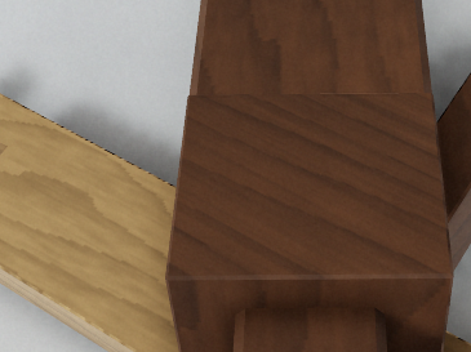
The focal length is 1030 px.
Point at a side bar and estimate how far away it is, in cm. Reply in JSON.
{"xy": [58, 182], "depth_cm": 14.2}
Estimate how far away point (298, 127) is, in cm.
10.5
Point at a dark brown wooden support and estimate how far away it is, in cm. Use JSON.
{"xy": [278, 322], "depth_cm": 9.5}
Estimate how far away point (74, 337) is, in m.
0.146
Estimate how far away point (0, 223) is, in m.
0.141
